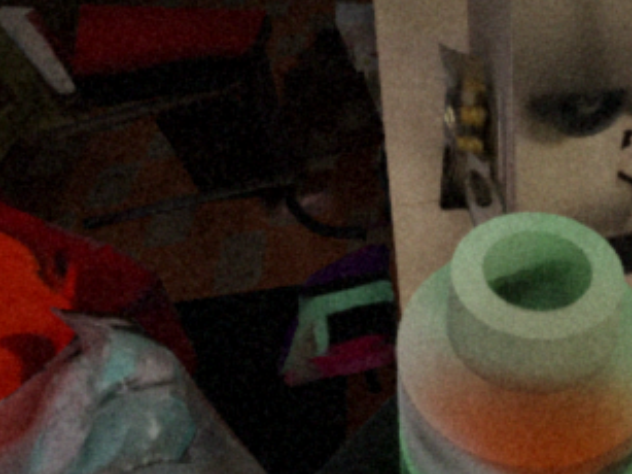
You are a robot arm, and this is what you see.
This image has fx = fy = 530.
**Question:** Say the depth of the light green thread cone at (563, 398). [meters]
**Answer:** Approximately 0.061 meters.

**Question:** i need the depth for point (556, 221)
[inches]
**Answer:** Approximately 2.7 inches.

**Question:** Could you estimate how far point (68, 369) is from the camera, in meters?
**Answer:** Approximately 0.662 meters.

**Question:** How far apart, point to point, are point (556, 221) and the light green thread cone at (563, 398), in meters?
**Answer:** Approximately 0.024 meters.

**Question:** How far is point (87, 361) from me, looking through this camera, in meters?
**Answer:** Approximately 0.653 meters.

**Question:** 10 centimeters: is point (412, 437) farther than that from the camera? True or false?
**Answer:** False.

